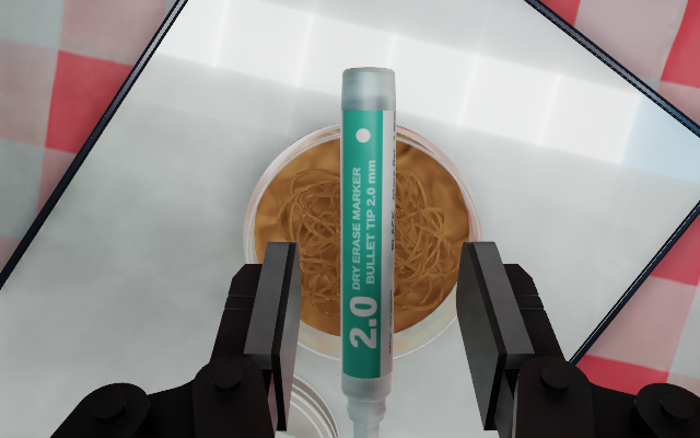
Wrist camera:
Q: Camera distance of the green marker at <368, 271>?
A: Roughly 181mm from the viewpoint.
Q: What depth would a depth sensor at the camera report for the spot at pixel <313, 295>?
A: About 219mm.
Q: What's the distance from my viewpoint to the spot at pixel <633, 205>?
A: Estimated at 262mm.
Q: Q: distance between the spot at pixel <388, 229> and the spot at pixel <633, 205>?
A: Best guess: 136mm.
